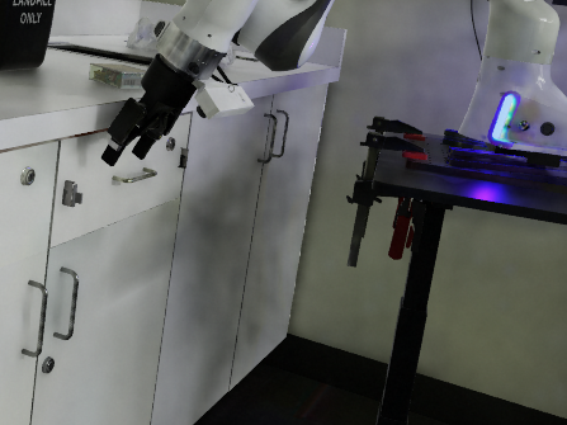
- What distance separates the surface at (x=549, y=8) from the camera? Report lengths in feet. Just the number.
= 5.0
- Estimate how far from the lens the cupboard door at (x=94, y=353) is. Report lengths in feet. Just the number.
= 4.7
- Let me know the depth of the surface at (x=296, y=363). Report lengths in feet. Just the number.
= 8.3
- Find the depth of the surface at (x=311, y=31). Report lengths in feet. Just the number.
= 4.0
